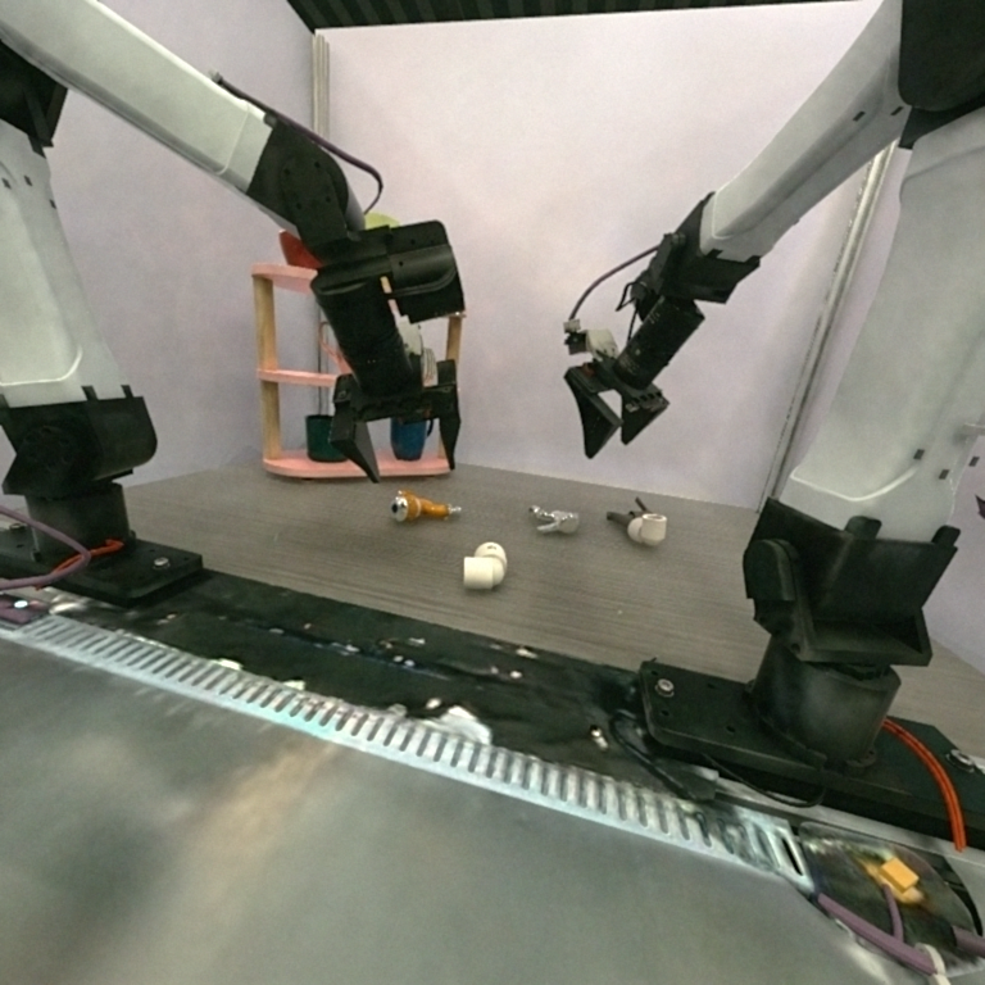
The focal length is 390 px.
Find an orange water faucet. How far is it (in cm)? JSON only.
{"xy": [404, 505], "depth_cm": 57.7}
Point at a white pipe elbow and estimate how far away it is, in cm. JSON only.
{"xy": [482, 571], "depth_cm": 41.5}
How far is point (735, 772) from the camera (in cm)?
24.3
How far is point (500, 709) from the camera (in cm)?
27.3
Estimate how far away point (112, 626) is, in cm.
30.8
